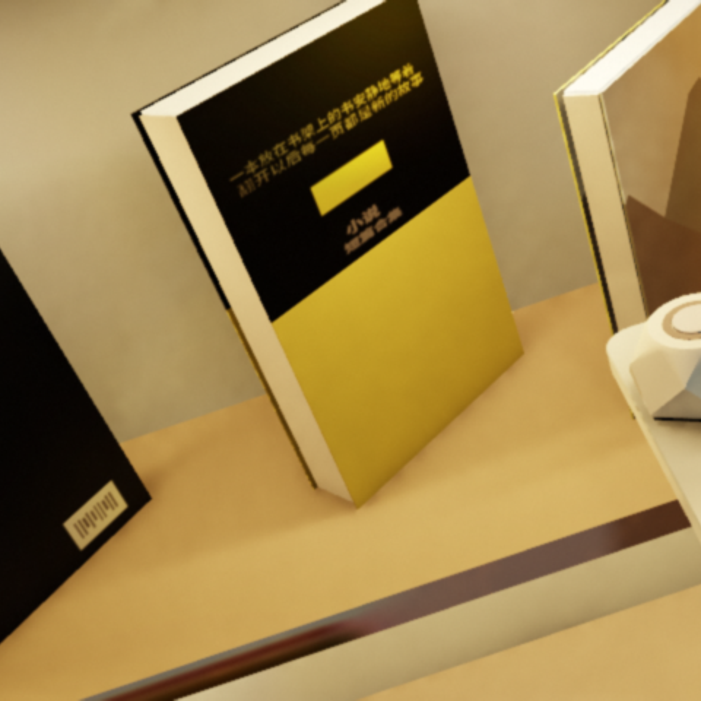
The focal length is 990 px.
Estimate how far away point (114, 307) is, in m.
0.69
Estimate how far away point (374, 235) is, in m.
0.57
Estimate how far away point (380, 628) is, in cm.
54.8
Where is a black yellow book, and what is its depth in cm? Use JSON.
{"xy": [326, 273], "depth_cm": 55.2}
